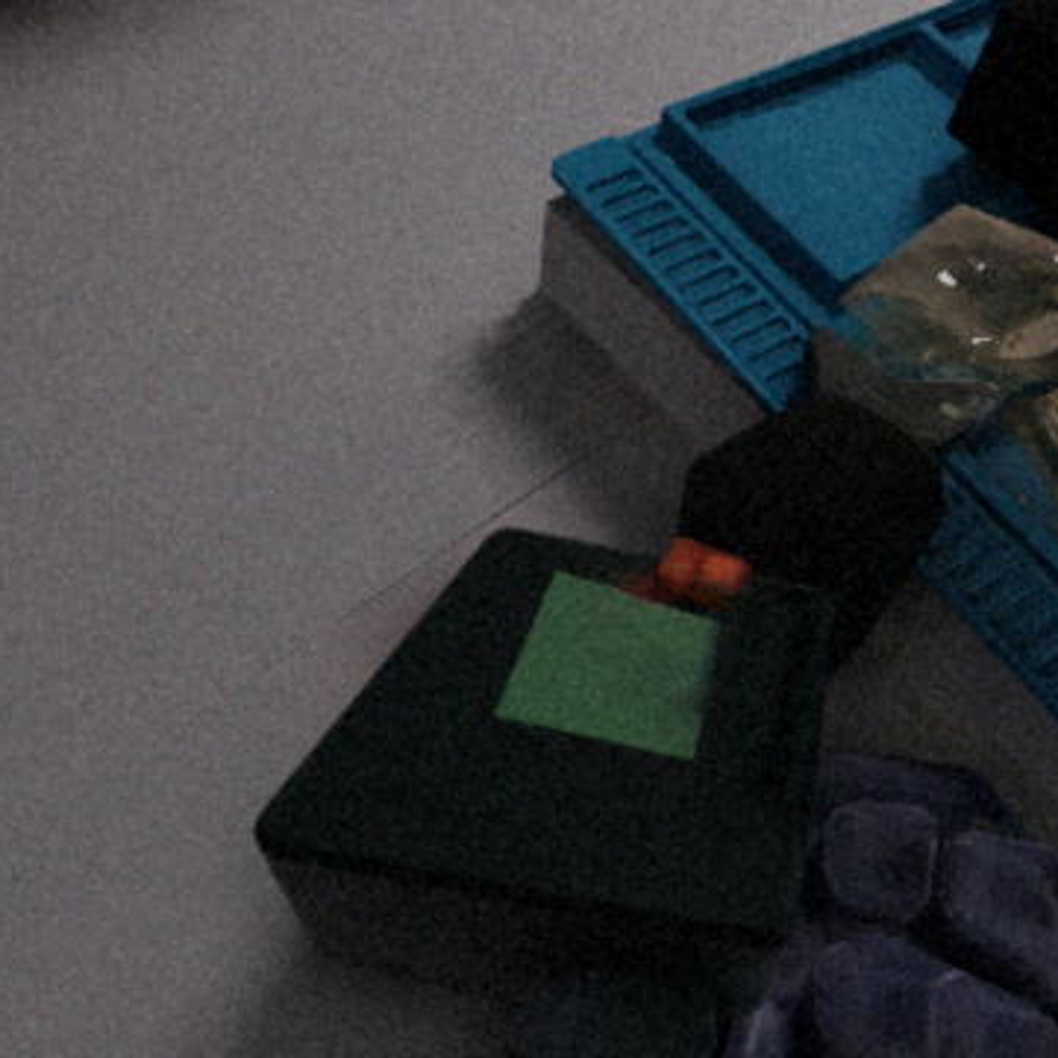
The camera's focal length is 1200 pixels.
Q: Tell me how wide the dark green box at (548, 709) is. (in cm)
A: Around 8 centimeters across.
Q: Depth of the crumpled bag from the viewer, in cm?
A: Somewhere near 27 centimeters.
